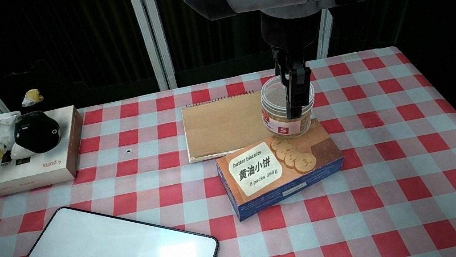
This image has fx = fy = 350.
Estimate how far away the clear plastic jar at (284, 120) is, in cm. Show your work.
Physical size ≈ 7.7 cm
Edges: (262, 120), (310, 122)
Size in pixels = √((310 - 262)² + (122 - 120)²) = 48 px
Distance from the camera = focal length × physical size / size in pixels = 350 × 7.7 / 48 = 56.1 cm
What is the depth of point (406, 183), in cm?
58.6
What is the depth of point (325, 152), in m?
0.59
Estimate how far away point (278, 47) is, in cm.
44.2
